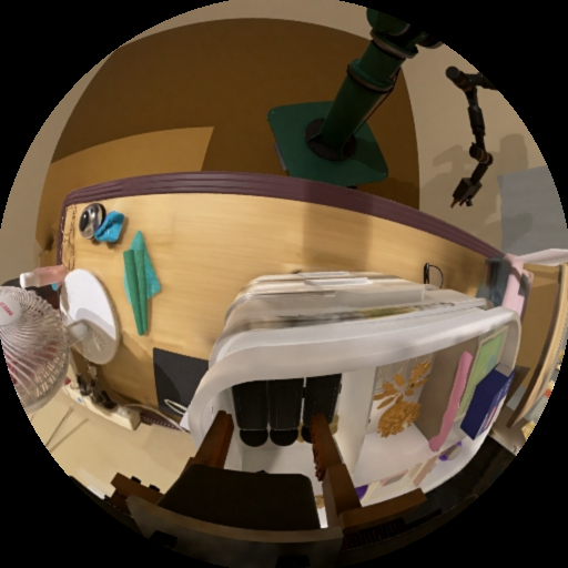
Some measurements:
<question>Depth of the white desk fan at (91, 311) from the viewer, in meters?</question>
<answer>0.261 m.</answer>
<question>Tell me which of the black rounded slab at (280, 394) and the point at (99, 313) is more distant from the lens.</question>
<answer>The point at (99, 313).</answer>
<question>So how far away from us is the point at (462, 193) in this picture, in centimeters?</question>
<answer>49.7 cm.</answer>
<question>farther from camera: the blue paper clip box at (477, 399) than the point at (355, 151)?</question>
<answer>No.</answer>
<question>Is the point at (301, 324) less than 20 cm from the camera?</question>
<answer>Yes.</answer>
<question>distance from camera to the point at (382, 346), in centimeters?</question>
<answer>7.1 cm.</answer>
